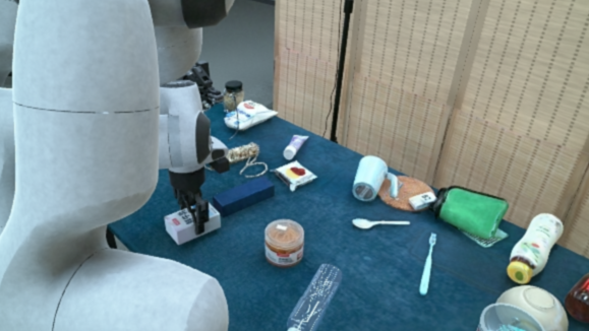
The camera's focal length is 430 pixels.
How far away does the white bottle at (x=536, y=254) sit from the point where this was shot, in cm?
88.4 cm.

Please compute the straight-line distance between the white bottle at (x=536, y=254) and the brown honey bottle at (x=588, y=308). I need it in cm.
12.9 cm.

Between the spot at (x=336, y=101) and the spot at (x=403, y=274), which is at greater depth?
The spot at (x=336, y=101).

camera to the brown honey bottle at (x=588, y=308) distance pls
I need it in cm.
78.7 cm.

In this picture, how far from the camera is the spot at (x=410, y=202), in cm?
109.1 cm.

